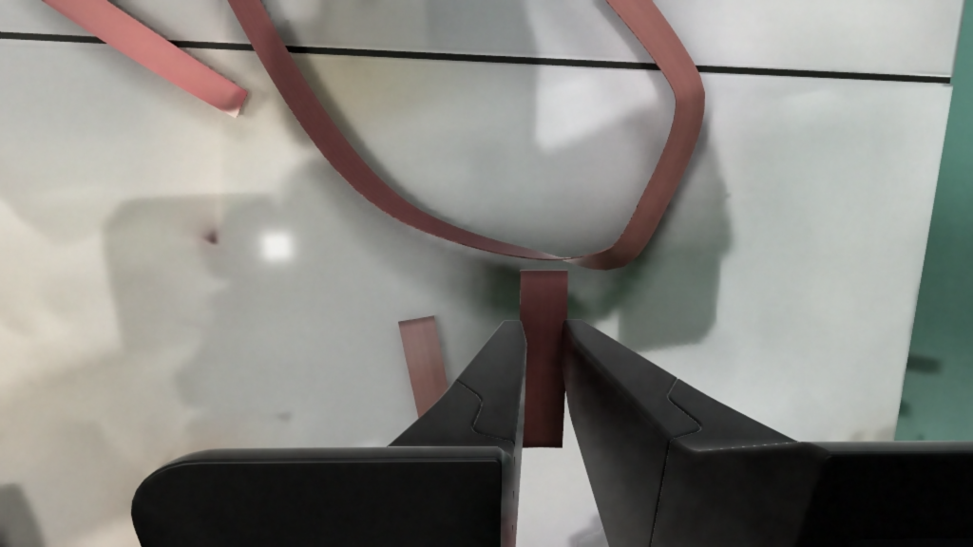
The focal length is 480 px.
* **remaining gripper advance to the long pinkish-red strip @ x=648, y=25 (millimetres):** 73
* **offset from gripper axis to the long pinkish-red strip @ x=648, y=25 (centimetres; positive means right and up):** (4, 7)
